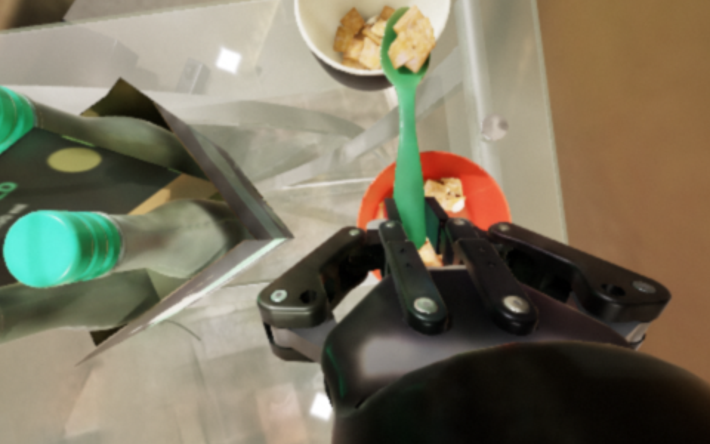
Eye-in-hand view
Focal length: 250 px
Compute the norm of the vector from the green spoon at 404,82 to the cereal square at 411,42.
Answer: About 2.3 centimetres.
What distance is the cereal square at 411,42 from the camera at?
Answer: About 15.9 centimetres.
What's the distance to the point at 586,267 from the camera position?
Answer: About 9.0 centimetres.
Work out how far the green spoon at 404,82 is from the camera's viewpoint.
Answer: About 16.6 centimetres.
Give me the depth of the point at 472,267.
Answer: About 8.8 centimetres.
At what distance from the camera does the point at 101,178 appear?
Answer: About 11.2 centimetres.
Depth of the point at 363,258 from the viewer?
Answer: About 12.4 centimetres.
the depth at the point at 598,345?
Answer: About 3.8 centimetres.
